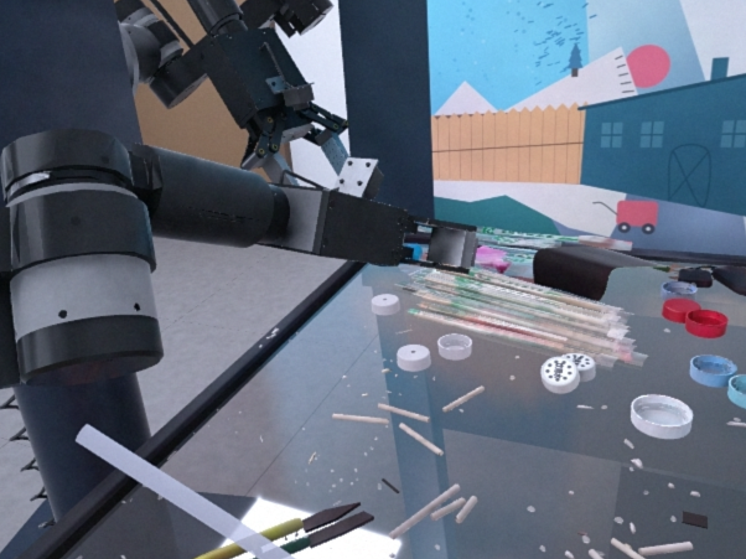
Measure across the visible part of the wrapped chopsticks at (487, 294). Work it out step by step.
True size ≈ 22.4 cm
Edges: (412, 275), (619, 328)
Size in the image = √((619 − 412)² + (328 − 275)²) = 214 px
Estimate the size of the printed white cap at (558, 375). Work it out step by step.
True size ≈ 2.9 cm
Edges: (541, 375), (579, 375)
Size in the image = 579 − 541 = 38 px
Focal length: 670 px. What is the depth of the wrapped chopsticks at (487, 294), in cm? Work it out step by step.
Depth = focal length × true size / size in the image = 670 × 22.4 / 214 = 70.1 cm
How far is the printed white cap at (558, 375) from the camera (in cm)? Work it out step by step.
Depth = focal length × true size / size in the image = 670 × 2.9 / 38 = 51.1 cm
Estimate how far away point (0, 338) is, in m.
0.276
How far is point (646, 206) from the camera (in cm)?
75.9
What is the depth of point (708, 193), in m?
0.724
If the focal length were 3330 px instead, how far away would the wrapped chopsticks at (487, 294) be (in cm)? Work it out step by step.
Depth = focal length × true size / size in the image = 3330 × 22.4 / 214 = 348.6 cm
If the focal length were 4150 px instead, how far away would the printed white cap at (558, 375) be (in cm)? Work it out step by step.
Depth = focal length × true size / size in the image = 4150 × 2.9 / 38 = 316.7 cm
